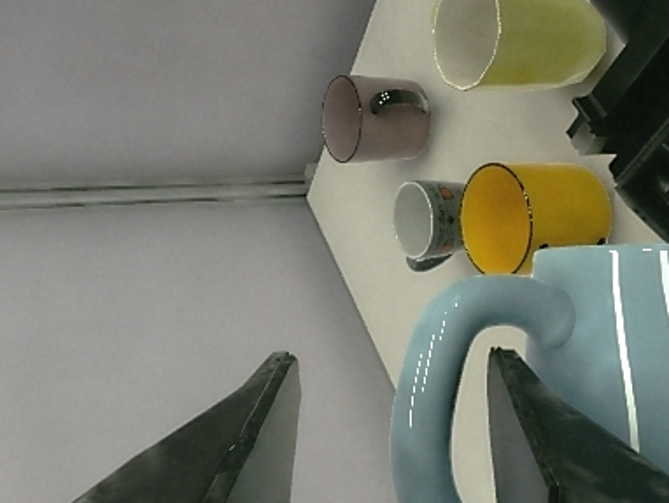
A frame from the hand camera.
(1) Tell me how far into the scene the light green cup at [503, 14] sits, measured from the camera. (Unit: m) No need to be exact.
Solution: I'd estimate 0.51 m.
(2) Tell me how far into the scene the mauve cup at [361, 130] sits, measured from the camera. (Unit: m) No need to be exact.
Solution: I'd estimate 0.76 m.
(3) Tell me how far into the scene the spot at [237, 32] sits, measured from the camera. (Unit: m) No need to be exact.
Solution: I'd estimate 0.93 m.
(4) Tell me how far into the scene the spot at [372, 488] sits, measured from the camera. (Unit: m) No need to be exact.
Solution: I'd estimate 0.86 m.
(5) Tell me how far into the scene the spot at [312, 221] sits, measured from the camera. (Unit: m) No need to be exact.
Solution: I'd estimate 1.13 m.
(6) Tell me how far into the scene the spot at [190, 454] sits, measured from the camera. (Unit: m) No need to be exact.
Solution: I'd estimate 0.14 m.
